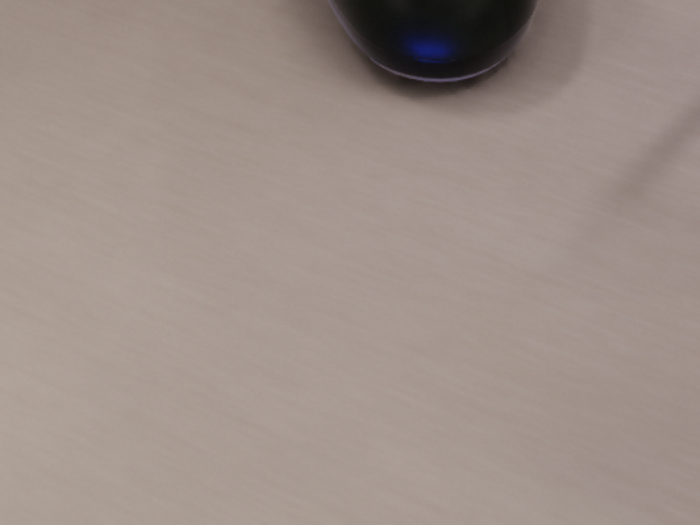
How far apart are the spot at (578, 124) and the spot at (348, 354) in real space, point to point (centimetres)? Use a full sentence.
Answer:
The 3D distance between the spot at (578, 124) and the spot at (348, 354) comes to 10.1 cm.
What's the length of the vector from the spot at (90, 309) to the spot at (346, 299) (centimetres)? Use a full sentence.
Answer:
Between the spot at (90, 309) and the spot at (346, 299), the distance is 5.5 cm.
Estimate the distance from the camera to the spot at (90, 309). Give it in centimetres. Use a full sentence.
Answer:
The spot at (90, 309) has a depth from the camera of 43.6 cm.
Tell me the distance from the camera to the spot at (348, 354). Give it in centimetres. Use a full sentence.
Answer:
The distance from the camera to the spot at (348, 354) is 42.3 cm.
